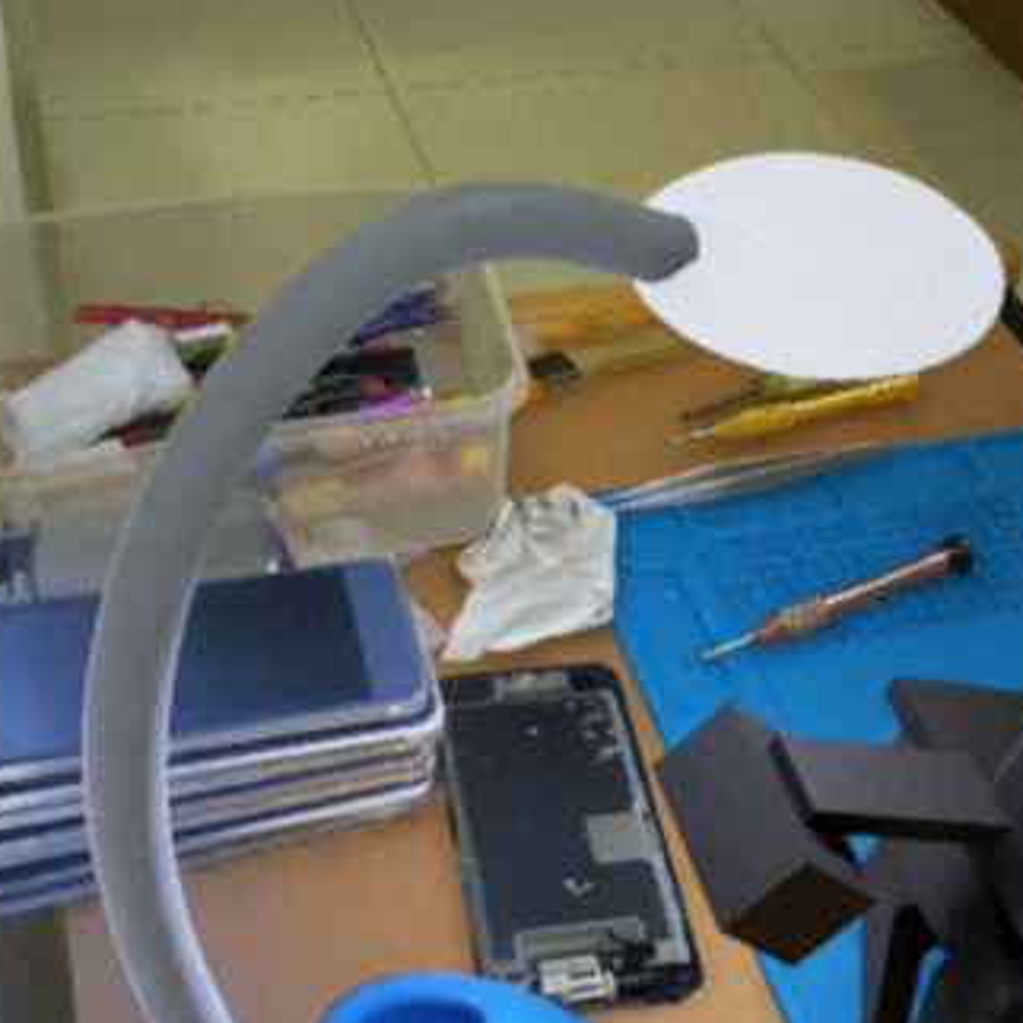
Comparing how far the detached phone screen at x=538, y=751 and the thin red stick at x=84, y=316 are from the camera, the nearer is the detached phone screen.
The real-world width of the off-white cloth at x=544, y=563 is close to 5.4 centimeters.
